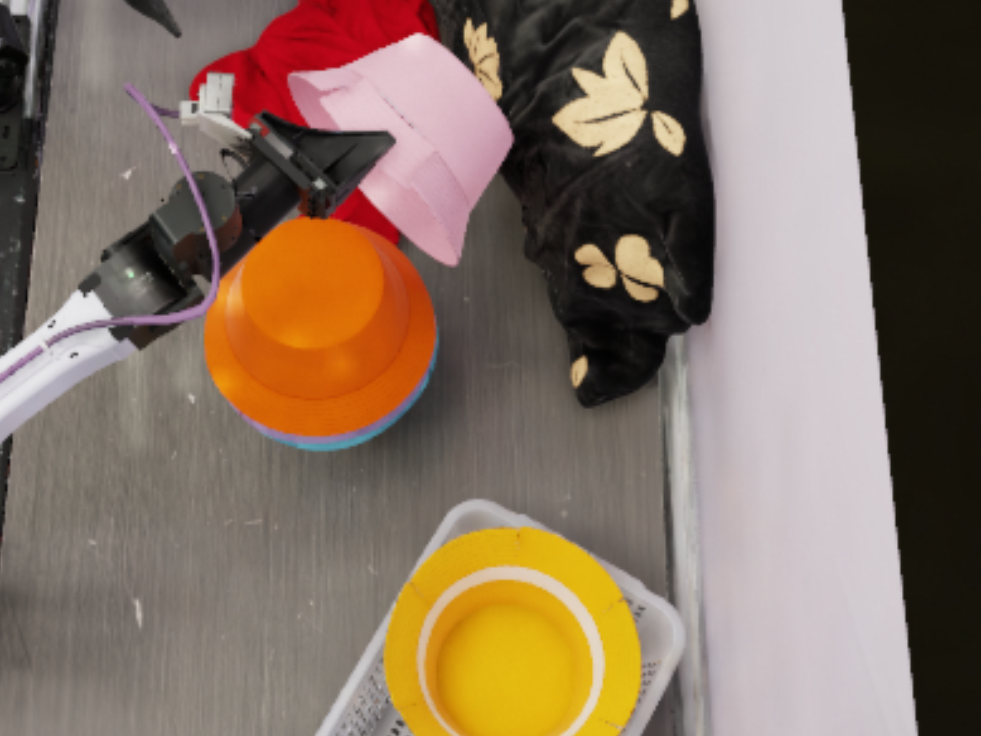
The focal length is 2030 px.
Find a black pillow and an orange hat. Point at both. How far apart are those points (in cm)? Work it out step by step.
Black pillow: pixel (573, 39), depth ≈ 208.6 cm
Orange hat: pixel (298, 359), depth ≈ 196.0 cm
Gap in the image plane ≈ 41.7 cm
Depth gap = 208.6 − 196.0 = 12.6 cm
Distance = √(gap in the image plane² + depth gap²) = √(41.7² + 12.6²) = 43.6 cm
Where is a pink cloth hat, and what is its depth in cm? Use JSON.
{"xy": [452, 109], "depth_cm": 185.3}
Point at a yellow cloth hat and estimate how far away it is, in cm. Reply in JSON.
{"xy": [500, 676], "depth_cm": 204.3}
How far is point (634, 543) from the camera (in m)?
2.126
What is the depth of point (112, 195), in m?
2.322
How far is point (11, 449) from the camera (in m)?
2.205
